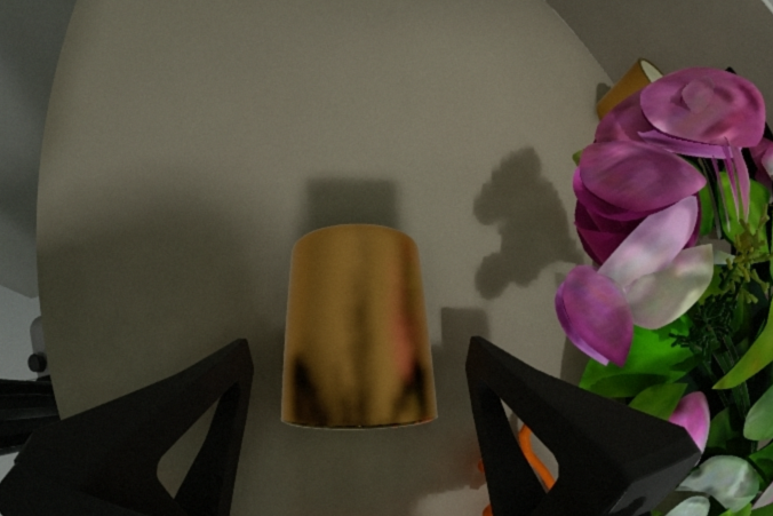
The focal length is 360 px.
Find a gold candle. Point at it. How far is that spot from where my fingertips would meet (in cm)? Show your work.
Where the fingertips would meet: at (358, 355), depth ≈ 11.3 cm
Gold candle: at (384, 339), depth ≈ 10.0 cm
Ahead = object depth - fingertip depth = 10.0 - 11.3 = -1.3 cm
Right of the fingertips ≈ 0.8 cm
Down from the fingertips ≈ -0.9 cm
Distance = sqrt(ahead^2 + right^2 + down^2) = sqrt((-1.3)^2 + 0.8^2 + (-0.9)^2) = 1.8 cm
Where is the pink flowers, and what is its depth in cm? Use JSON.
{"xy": [714, 380], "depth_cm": 13.3}
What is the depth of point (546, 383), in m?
0.069
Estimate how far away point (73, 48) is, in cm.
16.6
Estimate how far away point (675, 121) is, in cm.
6.4
